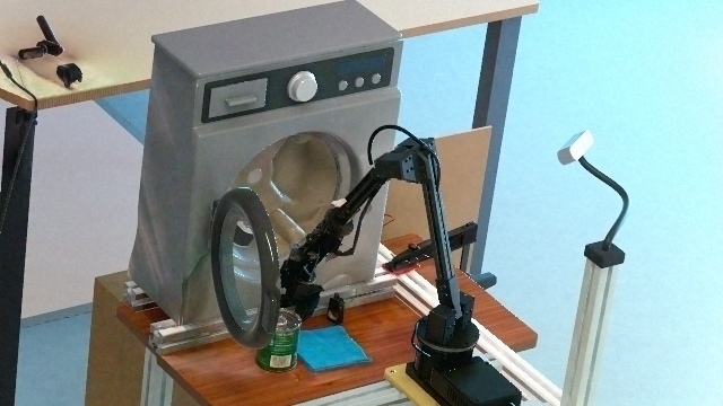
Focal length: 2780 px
The depth of the grey washing machine soap drawer at (x=236, y=93) is 4.25 m.
The distance from the camera to the small black bottle at (x=338, y=303) is 4.52 m.
The white washing machine dial at (x=299, y=86) lies at roughly 4.30 m from the camera.
The depth of the spot at pixel (x=266, y=116) is 4.31 m.
The camera's distance to the blue folded cloth at (x=311, y=347) comes out to 4.46 m.
